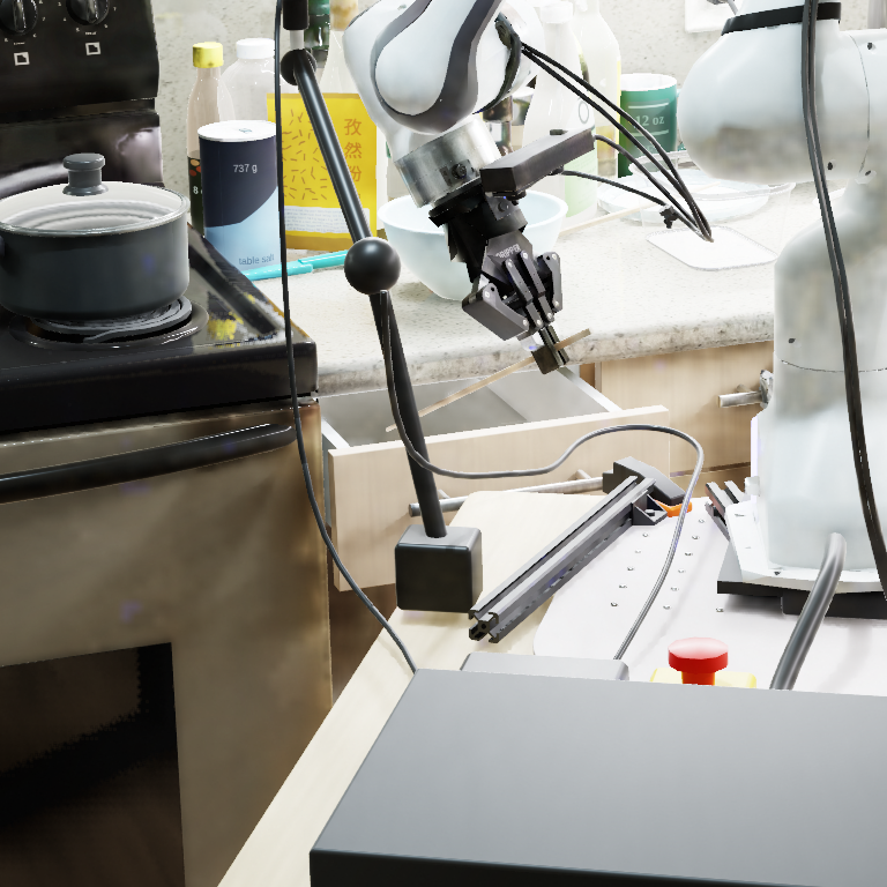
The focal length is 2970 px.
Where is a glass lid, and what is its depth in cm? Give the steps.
Pixel: (42, 209)
Opposite edges: (2, 198), (175, 191)
Span in the image = sqrt((175 - 2)^2 + (198 - 191)^2) = 173 px
Physical span ≈ 16.1 cm
Distance = focal length * physical span / span in the image = 2970 * 16.1 / 173 = 276.4 cm
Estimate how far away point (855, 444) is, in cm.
212.1
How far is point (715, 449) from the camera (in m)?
2.892
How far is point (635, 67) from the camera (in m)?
3.371
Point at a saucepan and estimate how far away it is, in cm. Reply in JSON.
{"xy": [39, 270], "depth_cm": 265.6}
